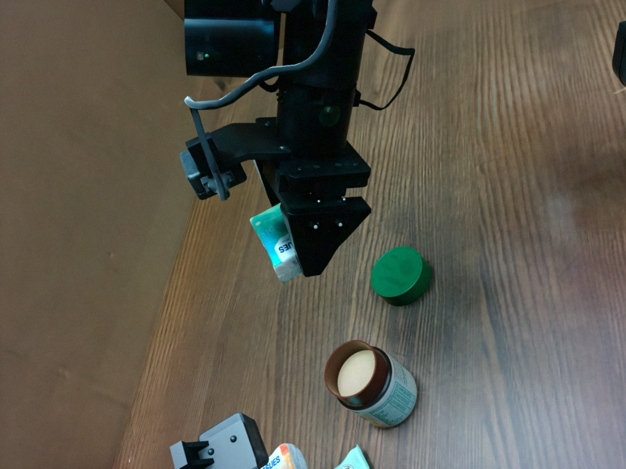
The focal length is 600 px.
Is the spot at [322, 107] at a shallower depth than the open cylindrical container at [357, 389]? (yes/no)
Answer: Yes.
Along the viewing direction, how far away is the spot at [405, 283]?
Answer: 671mm.
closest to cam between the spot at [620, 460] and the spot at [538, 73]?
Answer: The spot at [620, 460].
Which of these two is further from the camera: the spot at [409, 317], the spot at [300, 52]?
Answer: The spot at [409, 317].
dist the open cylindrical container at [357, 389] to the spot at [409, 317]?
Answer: 122mm.
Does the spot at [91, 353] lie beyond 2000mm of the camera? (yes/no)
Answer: No.
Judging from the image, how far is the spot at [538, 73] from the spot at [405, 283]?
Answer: 327mm.
